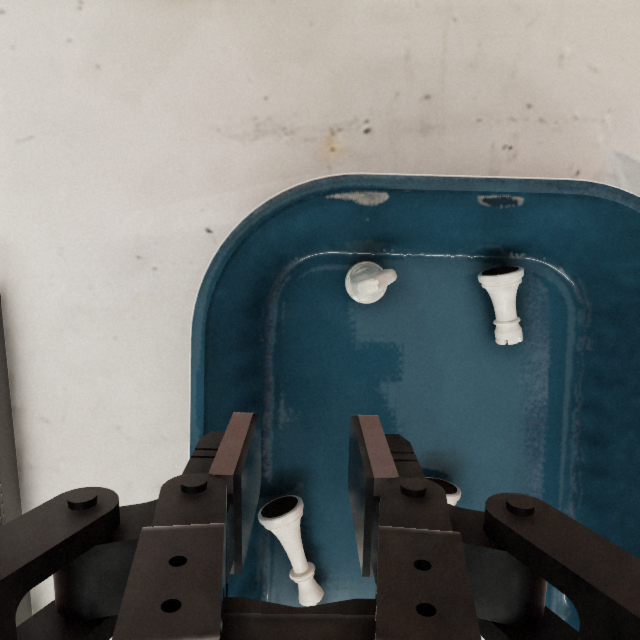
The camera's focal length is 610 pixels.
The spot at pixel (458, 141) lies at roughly 0.247m from the camera.
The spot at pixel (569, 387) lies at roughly 0.251m from the camera.
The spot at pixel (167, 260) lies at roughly 0.249m from the camera.
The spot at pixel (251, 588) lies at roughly 0.248m from the camera.
